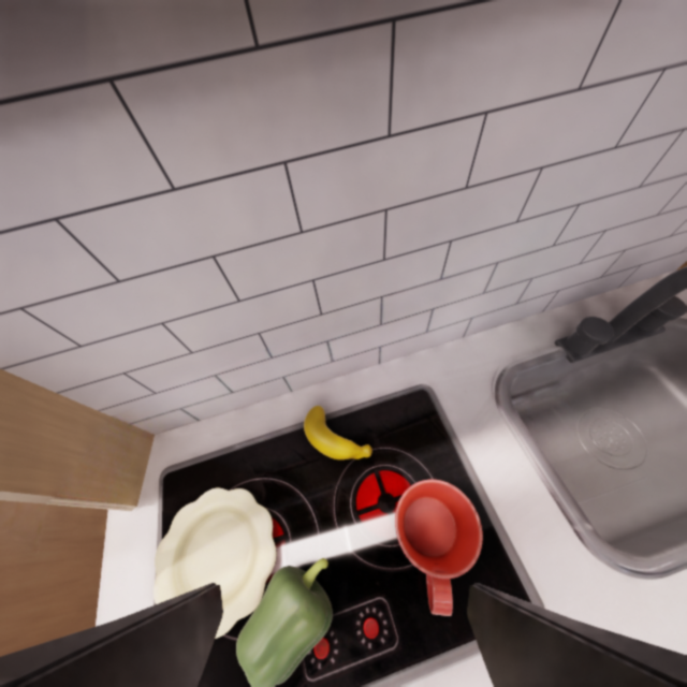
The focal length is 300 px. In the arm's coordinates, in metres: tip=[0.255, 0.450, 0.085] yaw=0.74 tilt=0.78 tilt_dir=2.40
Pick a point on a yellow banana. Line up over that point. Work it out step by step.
Yellow banana: at (327, 440)
Where the gripper would land: (362, 555)
Offset right in the image ≈ -0.027 m
Offset up in the image ≈ 0.083 m
Image right, in the arm's axes = (cos(yaw), sin(yaw)) = (cos(0.74), sin(0.74)) = (0.738, 0.674)
Image up, in the arm's axes = (-sin(yaw), cos(yaw)) = (-0.674, 0.738)
Move = offset right × image right + offset up × image up = -0.027 × (0.738, 0.674) + 0.083 × (-0.674, 0.738) = (-0.076, 0.043) m
Goal = tip + move = (0.255, 0.450) + (-0.076, 0.043) = (0.179, 0.493) m
Length of the move = √((-0.076)² + 0.043²) = 0.087 m
Already lined up (within 0.02 m)? 0.087 ≥ 0.02, so no
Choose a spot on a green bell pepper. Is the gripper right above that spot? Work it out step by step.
Green bell pepper: at (273, 634)
Where the gripper would land: (362, 555)
Offset right in the image ≈ -0.055 m
Offset up in the image ≈ -0.038 m
Image right, in the arm's axes = (cos(yaw), sin(yaw)) = (cos(0.74), sin(0.74)) = (0.738, 0.674)
Image up, in the arm's axes = (-sin(yaw), cos(yaw)) = (-0.674, 0.738)
Move = offset right × image right + offset up × image up = -0.055 × (0.738, 0.674) + (-0.038) × (-0.674, 0.738) = (-0.015, -0.065) m
Goal = tip + move = (0.255, 0.450) + (-0.015, -0.065) = (0.240, 0.385) m
Length of the move = √((-0.015)² + (-0.065)²) = 0.067 m
Lined up (within 0.02 m)? 0.067 ≥ 0.02, so no
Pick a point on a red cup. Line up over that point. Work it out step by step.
Red cup: at (442, 550)
Where the gripper would land: (362, 555)
Offset right in the image ≈ 0.062 m
Offset up in the image ≈ 0.004 m
Image right, in the arm's axes = (cos(yaw), sin(yaw)) = (cos(0.74), sin(0.74)) = (0.738, 0.674)
Image up, in the arm's axes = (-sin(yaw), cos(yaw)) = (-0.674, 0.738)
Move = offset right × image right + offset up × image up = 0.062 × (0.738, 0.674) + 0.004 × (-0.674, 0.738) = (0.043, 0.045) m
Goal = tip + move = (0.255, 0.450) + (0.043, 0.045) = (0.298, 0.495) m
Length of the move = √(0.043² + 0.045²) = 0.062 m
Already lined up (within 0.02 m)? 0.062 ≥ 0.02, so no
